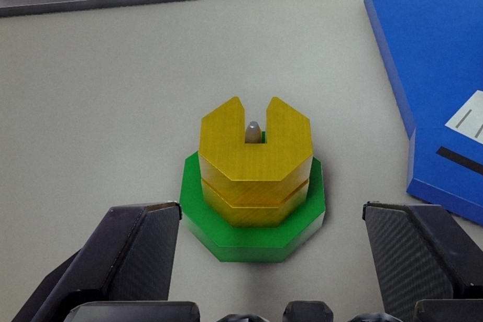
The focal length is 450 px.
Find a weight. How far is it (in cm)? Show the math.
Position in the image: (243, 180)
Opposite edges: (198, 150), (312, 150)
Size in pixels = 312 − 198 = 114 px
Physical size ≈ 3.6 cm
Depth = focal length × physical size / size in pixels = 450 × 3.6 / 114 = 14.2 cm
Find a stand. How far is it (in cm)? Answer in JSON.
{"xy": [194, 208], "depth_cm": 15.9}
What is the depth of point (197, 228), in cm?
15.6
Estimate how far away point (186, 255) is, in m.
0.162
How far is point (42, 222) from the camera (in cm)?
16.8
